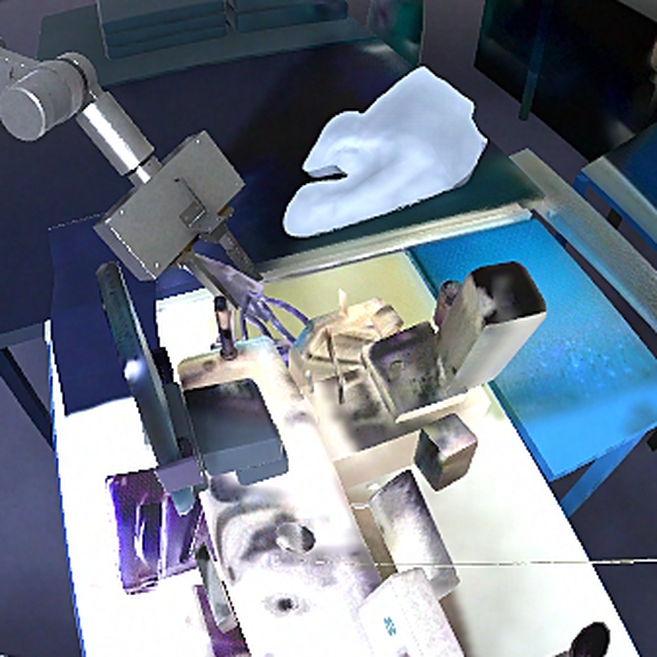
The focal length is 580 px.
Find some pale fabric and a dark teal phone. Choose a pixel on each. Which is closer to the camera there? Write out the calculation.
Pale fabric: at (429, 123), depth ≈ 103.5 cm
Dark teal phone: at (153, 414), depth ≈ 27.4 cm
Comparison: 27.4 < 103.5
Answer: dark teal phone
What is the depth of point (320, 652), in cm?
33.9
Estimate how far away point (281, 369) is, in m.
0.487
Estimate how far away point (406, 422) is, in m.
0.482
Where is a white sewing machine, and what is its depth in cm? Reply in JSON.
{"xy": [353, 654], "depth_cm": 33.9}
